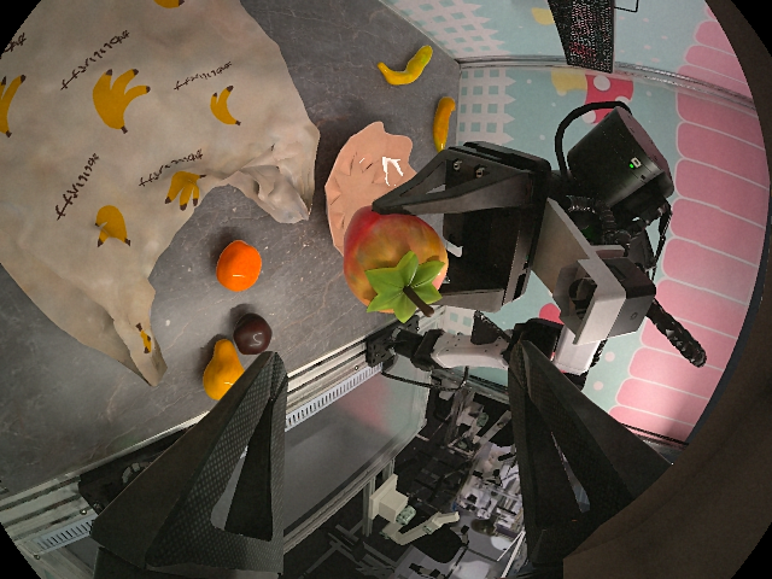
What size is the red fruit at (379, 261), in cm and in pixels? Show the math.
Actual size ≈ 5.1 cm
Endpoints: (343, 253), (443, 277)
Apparent size = √((443 - 343)² + (277 - 253)²) = 103 px
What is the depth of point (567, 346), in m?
0.354
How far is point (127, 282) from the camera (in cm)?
20.9
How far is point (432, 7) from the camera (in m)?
0.478
